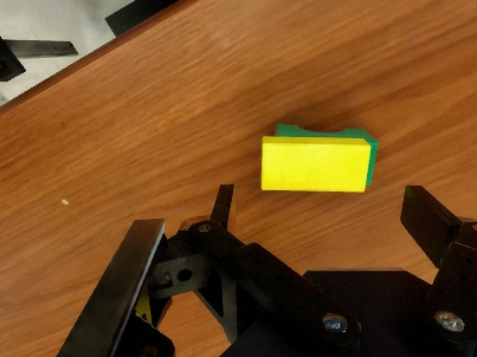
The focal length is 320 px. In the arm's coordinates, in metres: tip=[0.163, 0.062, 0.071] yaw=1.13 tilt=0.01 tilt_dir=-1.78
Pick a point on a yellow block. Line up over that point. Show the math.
Yellow block: pixel (308, 153)
Where the gripper would land: (312, 182)
Error right in the picture ~ -0.003 m
Error up in the picture ~ 0.018 m
Picture right, in the arm's axes = (cos(yaw), sin(yaw)) = (cos(1.13), sin(1.13)) = (0.427, 0.904)
Picture up, in the arm's axes = (-sin(yaw), cos(yaw)) = (-0.904, 0.427)
Move = error right * picture right + error up * picture up = -0.003 * (0.427, 0.904) + 0.018 * (-0.904, 0.427) = (-0.018, 0.005) m
Target = tip + move = (0.163, 0.062) + (-0.018, 0.005) = (0.145, 0.067) m
Distance to move = sqrt((-0.018)**2 + 0.005**2) = 0.019 m
Already lined up (within 0.02 m)? 0.019 < 0.02, so yes
